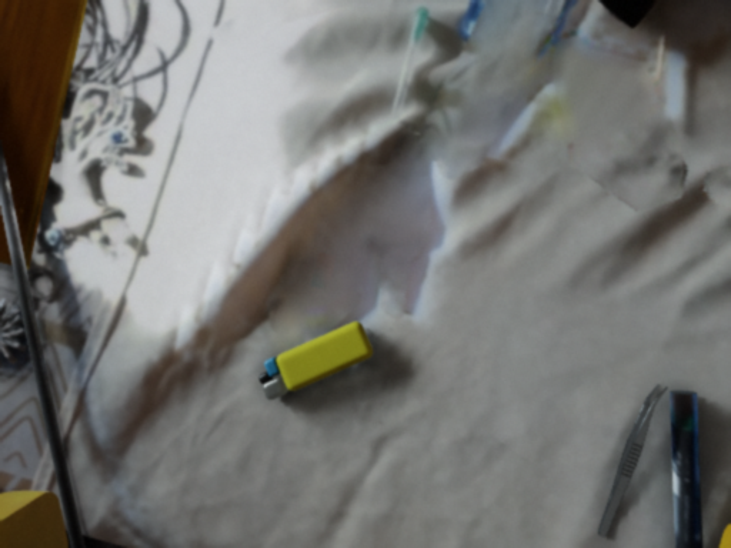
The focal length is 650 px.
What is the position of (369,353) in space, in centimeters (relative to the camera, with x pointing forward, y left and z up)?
(34.1, -0.2, -4.2)

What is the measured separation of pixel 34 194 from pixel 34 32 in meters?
0.09

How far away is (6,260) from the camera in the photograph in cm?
35.4

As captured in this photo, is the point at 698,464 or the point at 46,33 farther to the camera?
the point at 46,33

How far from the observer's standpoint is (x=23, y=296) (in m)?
0.34

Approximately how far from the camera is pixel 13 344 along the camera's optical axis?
35.1 centimetres

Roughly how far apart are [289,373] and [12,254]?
6.33 inches

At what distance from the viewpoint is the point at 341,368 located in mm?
342

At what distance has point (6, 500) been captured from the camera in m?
0.09

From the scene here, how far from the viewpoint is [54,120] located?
0.36m

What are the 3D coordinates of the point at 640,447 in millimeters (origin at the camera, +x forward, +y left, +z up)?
(339, -144, -91)

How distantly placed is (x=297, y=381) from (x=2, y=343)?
0.16 metres

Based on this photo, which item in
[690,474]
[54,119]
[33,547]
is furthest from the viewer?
[54,119]

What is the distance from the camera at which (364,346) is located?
340mm

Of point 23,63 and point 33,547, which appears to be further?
point 23,63

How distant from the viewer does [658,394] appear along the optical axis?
33.8cm

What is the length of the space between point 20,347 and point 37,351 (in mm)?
17
